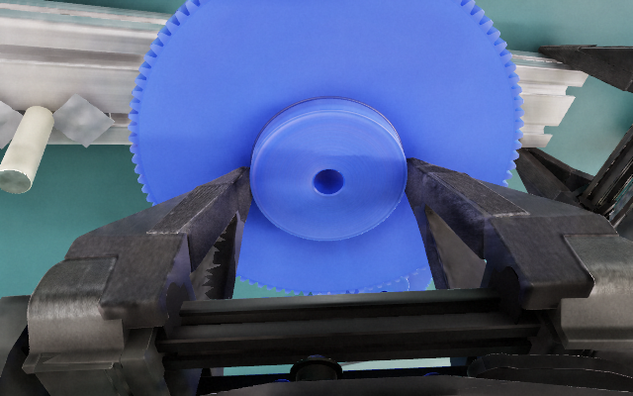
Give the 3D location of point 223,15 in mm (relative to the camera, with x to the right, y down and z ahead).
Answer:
(-29, -57, 131)

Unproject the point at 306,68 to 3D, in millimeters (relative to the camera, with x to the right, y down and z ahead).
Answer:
(-4, -44, 142)

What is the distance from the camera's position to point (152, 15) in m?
0.20

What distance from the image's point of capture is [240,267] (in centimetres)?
19.8

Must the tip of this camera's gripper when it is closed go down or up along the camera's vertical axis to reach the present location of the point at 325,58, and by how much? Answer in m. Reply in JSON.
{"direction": "up", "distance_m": 0.036}

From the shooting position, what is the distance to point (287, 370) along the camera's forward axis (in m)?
0.48

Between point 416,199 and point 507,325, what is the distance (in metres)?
0.07

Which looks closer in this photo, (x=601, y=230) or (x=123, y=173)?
(x=601, y=230)

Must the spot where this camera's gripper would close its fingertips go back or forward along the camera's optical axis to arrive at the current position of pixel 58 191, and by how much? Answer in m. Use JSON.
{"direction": "forward", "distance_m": 0.091}

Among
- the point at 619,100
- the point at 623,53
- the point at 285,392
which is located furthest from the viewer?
the point at 619,100

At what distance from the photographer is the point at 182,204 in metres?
0.11

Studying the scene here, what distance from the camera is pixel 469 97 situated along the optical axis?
0.492 feet

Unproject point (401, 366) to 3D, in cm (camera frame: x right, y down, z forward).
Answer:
(9.7, 19.4, 47.9)

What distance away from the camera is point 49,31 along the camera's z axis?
176mm

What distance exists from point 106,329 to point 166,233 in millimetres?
22

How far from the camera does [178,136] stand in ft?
0.51

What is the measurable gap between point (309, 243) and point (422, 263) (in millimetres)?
56

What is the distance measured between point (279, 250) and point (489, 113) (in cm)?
10.5

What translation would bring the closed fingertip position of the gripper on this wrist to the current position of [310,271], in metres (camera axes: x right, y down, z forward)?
(-0.007, 0.047, 0.035)

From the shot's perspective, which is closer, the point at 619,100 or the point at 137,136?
the point at 137,136

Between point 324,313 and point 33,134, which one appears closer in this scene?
point 324,313

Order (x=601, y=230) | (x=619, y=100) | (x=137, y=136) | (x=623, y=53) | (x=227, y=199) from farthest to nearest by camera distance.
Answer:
(x=619, y=100) > (x=623, y=53) > (x=137, y=136) > (x=227, y=199) > (x=601, y=230)

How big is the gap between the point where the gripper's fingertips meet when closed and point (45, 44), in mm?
133

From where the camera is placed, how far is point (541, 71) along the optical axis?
0.27 m

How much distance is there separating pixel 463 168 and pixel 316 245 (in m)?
0.07

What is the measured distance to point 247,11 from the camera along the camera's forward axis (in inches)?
5.14

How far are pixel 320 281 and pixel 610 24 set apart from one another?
281 mm
